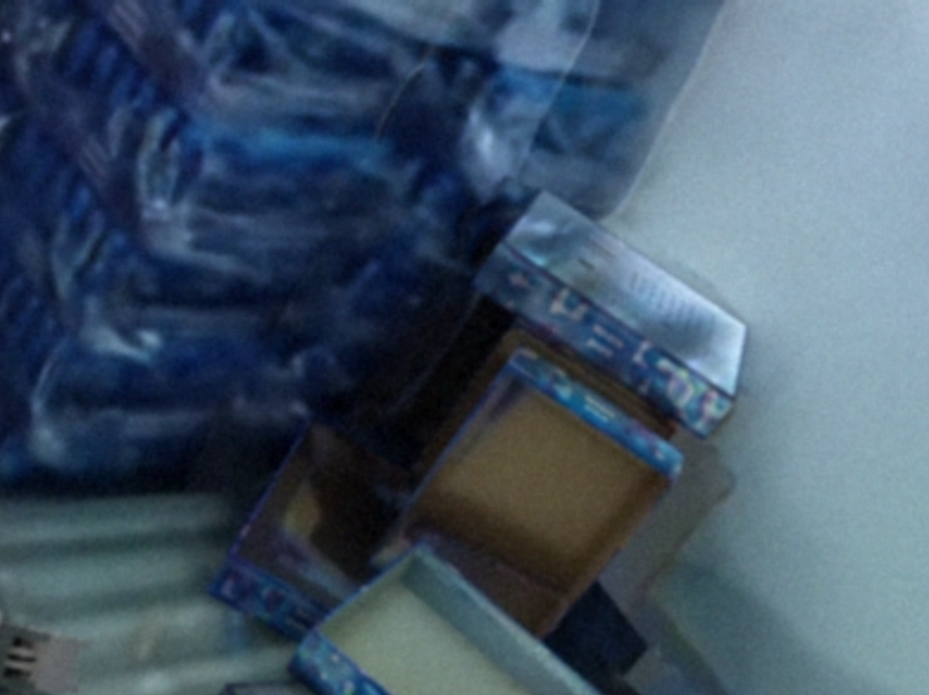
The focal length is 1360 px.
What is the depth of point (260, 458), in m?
0.898
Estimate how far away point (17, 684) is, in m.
0.611
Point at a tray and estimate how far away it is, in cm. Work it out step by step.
Location: (703, 358)
Edge pixels: (505, 234), (738, 389)
Apparent size = sqrt((738 - 505)^2 + (389 - 234)^2) = 280 px
Real size: about 16.3 cm
Distance = focal length * real size / apparent size = 1360 * 16.3 / 280 = 79.2 cm
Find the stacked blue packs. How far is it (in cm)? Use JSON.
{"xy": [391, 246], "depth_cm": 85.2}
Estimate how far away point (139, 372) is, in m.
0.798
